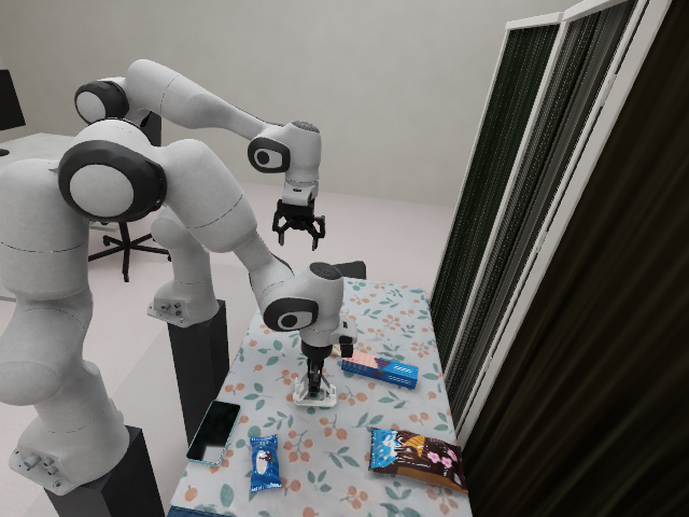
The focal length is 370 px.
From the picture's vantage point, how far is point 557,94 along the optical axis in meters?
0.943

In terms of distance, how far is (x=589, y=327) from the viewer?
0.670 meters

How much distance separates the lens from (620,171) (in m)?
0.594

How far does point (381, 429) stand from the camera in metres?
0.903

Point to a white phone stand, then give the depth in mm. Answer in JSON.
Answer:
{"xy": [301, 390], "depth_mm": 915}

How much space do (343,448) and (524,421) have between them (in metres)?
0.401

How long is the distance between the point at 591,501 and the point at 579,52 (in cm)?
91.9

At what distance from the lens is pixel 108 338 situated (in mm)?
1999

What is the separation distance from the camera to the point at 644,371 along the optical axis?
615 millimetres

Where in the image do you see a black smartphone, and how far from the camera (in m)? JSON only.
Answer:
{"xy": [204, 453], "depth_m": 0.777}

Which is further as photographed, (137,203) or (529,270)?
(529,270)

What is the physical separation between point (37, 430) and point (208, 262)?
555mm

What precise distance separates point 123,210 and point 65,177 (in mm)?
69

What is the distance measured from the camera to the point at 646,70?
0.545 metres

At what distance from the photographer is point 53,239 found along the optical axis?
0.477 m

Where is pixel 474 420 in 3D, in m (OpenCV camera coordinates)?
(0.320, 0.405, 0.939)

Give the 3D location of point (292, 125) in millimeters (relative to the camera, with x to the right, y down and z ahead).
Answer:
(-125, -310, 850)

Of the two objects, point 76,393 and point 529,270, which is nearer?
point 76,393

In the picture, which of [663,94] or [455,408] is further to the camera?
[455,408]

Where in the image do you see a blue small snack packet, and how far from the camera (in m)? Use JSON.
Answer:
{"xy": [262, 473], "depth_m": 0.747}
